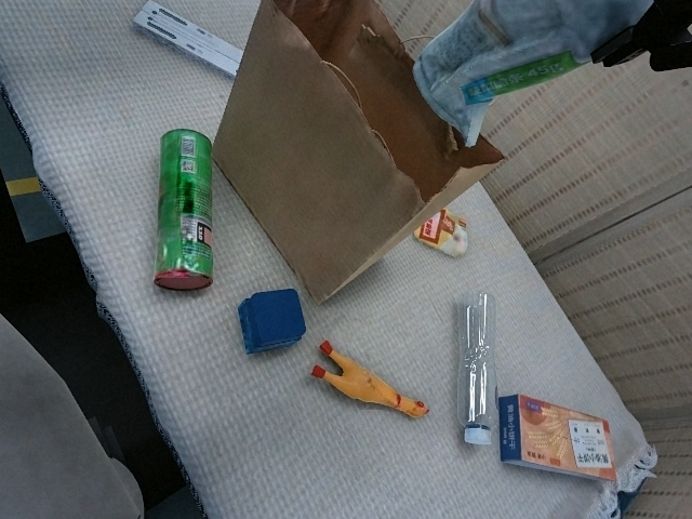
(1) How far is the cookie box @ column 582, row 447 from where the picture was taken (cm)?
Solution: 70.4
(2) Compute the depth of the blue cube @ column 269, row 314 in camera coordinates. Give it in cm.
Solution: 54.2
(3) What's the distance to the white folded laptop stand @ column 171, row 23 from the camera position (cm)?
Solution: 71.1
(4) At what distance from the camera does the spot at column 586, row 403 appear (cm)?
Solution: 80.9
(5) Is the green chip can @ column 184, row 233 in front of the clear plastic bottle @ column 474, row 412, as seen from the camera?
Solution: yep
